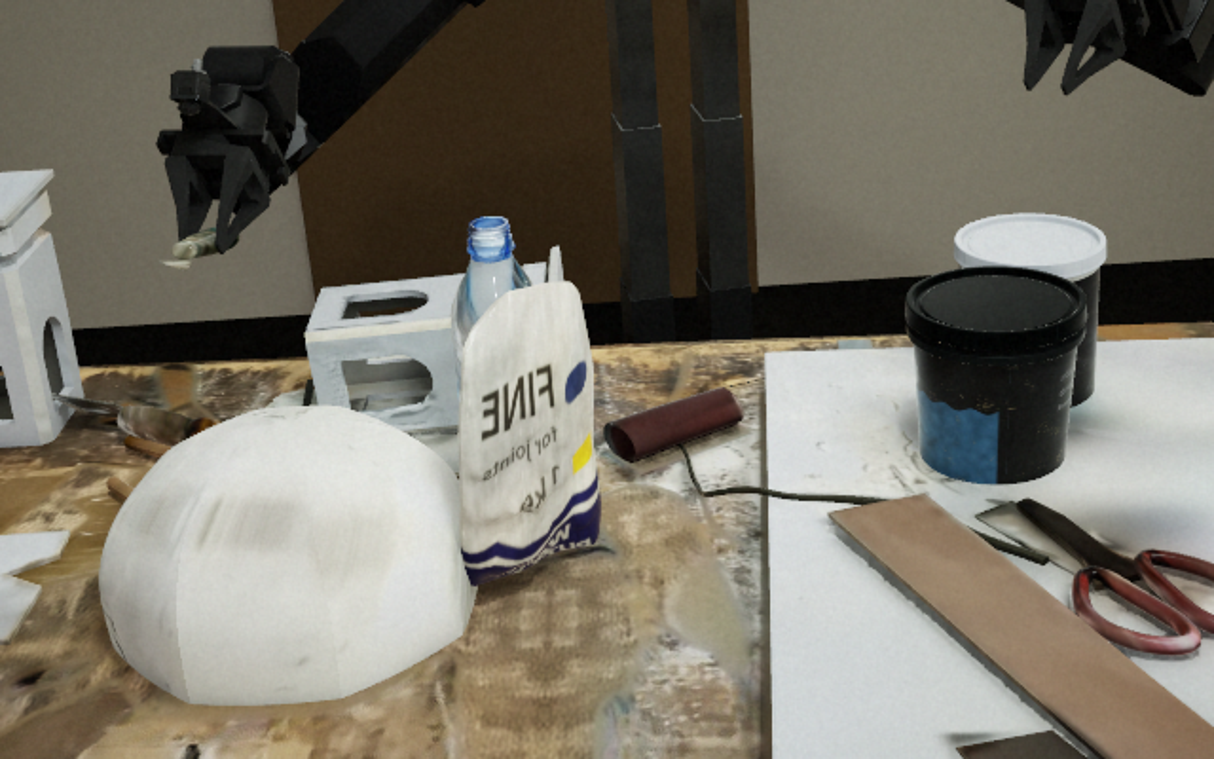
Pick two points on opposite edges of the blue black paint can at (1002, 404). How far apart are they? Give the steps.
True size: about 10.6 cm
Opposite edges: (916, 403), (1069, 406)
Size in the image = sqrt((1069 - 916)^2 + (406 - 403)^2) = 153 px
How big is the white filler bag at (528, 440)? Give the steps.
True size: about 19.4 cm
Opposite edges: (525, 288), (531, 566)
Size in the image = sqrt((531 - 525)^2 + (566 - 288)^2) = 278 px
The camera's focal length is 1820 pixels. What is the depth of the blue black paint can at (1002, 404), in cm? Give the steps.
Distance = focal length * true size / size in the image = 1820 * 10.6 / 153 = 126.1 cm
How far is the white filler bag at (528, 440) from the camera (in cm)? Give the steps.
Distance = focal length * true size / size in the image = 1820 * 19.4 / 278 = 127.0 cm
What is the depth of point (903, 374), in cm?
145.7
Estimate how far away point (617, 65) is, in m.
2.023
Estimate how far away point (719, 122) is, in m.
2.054
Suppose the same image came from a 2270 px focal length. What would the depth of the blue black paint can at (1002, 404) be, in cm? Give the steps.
Distance = focal length * true size / size in the image = 2270 * 10.6 / 153 = 157.3 cm
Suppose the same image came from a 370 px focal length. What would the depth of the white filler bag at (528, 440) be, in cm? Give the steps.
Distance = focal length * true size / size in the image = 370 * 19.4 / 278 = 25.8 cm
